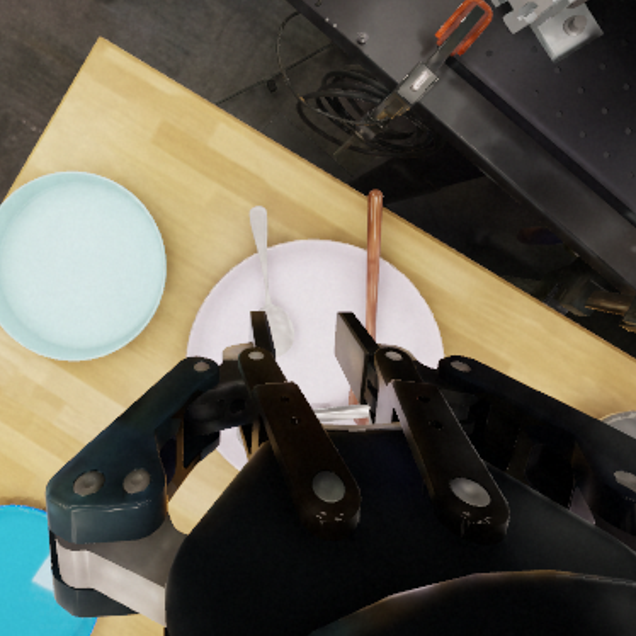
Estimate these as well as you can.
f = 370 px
- Depth to the wooden spoon at (373, 237), please. Reply in plain English.
- 353 millimeters or so.
- The light turquoise plate at (60, 264) — depth? Reply in plain English.
- Somewhere near 326 millimeters.
- For the log: distance between point (240, 512) and the light turquoise plate at (60, 264)? Reply in plain English.
- Around 362 millimeters.
- what is distance of the silver spoon at (279, 334) to the camera
Reply in plain English.
- That's 384 millimeters.
